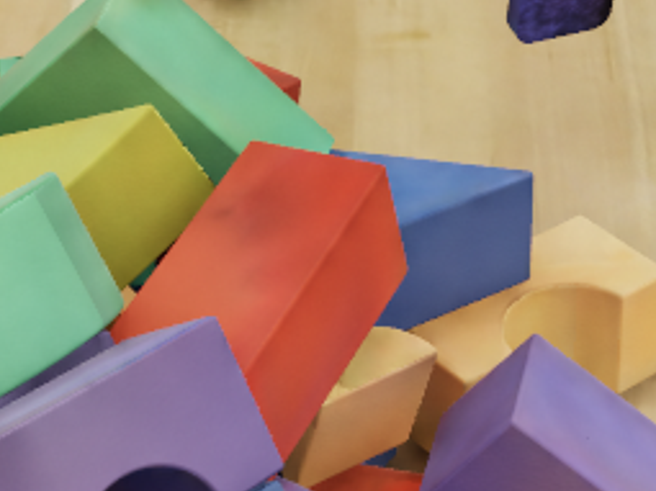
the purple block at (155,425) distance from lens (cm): 48.8
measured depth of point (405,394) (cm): 58.6
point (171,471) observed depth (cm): 49.4
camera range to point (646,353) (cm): 66.9
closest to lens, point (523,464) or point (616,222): point (523,464)
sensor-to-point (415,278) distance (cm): 62.9
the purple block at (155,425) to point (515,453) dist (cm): 10.0
